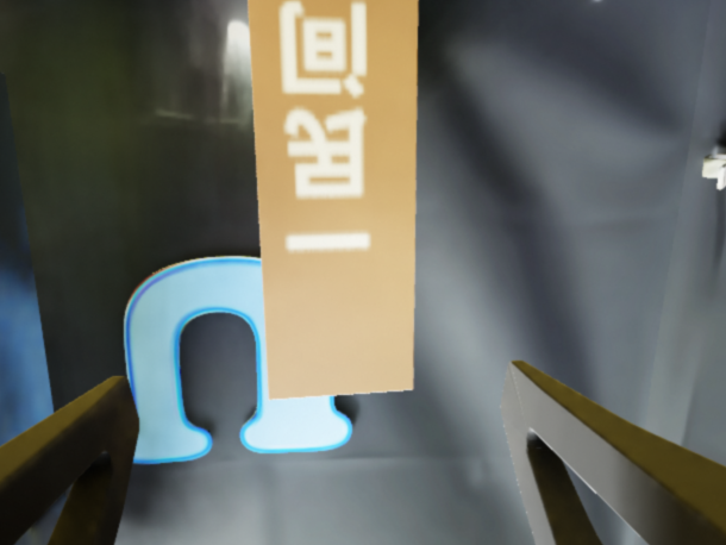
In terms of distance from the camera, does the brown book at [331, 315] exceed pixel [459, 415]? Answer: no
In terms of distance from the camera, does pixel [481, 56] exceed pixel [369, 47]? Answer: yes
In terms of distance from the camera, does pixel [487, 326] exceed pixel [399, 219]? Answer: yes
